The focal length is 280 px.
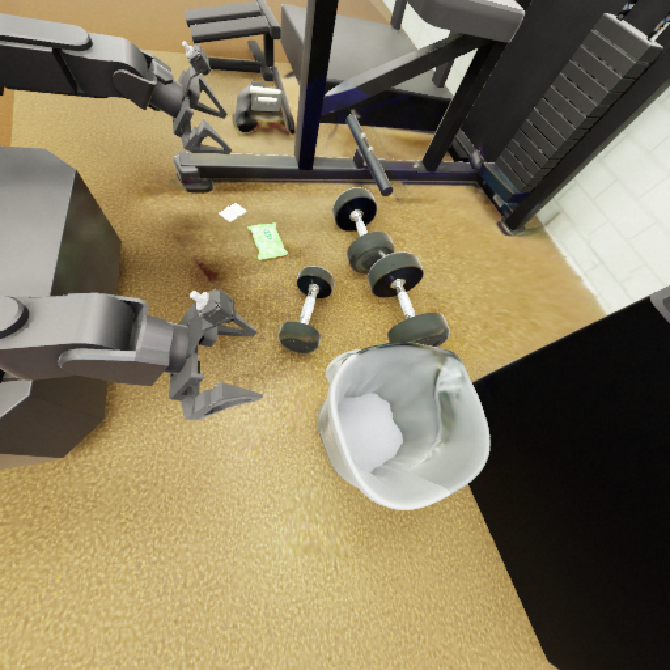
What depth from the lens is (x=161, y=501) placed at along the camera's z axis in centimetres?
58.1

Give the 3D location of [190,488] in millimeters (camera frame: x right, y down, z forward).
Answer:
(-310, 329, 601)

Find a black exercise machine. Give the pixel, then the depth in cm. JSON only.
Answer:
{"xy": [251, 96], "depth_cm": 118.9}

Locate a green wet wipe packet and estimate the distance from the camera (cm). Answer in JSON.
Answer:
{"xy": [270, 249], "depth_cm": 89.3}

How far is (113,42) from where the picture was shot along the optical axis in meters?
0.453

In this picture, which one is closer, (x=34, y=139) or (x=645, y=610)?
(x=645, y=610)

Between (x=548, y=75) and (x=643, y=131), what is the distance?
1.302 feet

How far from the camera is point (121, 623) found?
49.6 centimetres

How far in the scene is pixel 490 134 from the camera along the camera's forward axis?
4.404 feet

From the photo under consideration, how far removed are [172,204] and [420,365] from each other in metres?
0.927

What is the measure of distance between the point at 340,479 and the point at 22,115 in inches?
60.99

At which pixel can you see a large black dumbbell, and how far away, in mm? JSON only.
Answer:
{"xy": [394, 280], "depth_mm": 854}

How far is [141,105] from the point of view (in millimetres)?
501

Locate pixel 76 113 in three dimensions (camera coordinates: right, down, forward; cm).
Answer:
(-92.7, -79.5, 100.6)

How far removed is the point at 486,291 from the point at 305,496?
930 mm

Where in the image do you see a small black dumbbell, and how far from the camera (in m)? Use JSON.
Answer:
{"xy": [308, 276], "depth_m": 0.797}

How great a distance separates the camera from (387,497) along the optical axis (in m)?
0.424

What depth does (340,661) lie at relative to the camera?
535mm

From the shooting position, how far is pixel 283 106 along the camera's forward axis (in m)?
1.220

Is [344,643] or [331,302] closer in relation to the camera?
[344,643]

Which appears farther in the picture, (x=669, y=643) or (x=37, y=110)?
(x=37, y=110)
